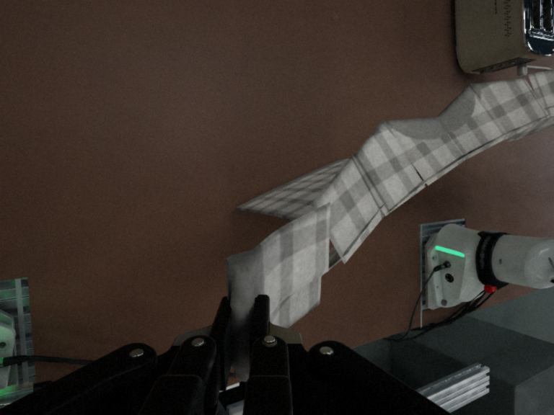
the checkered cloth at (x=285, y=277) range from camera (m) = 0.197
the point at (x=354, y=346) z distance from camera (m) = 0.817
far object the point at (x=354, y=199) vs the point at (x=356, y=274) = point at (x=356, y=274)
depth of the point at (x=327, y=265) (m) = 0.242
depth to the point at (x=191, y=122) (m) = 0.612
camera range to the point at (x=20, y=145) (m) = 0.496
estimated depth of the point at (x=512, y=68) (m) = 1.083
